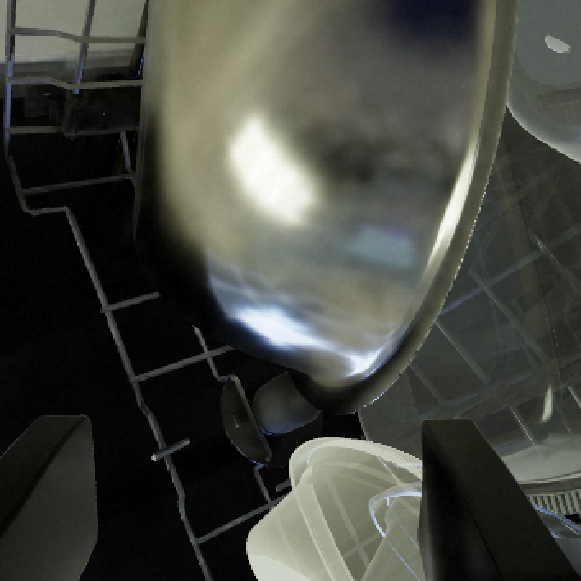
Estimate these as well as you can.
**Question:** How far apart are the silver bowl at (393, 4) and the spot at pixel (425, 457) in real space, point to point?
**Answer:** 142 millimeters

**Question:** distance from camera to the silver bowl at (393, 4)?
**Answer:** 176 millimeters

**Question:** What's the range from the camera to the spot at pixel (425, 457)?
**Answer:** 85 millimeters

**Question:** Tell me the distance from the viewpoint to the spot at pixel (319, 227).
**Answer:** 194 millimeters

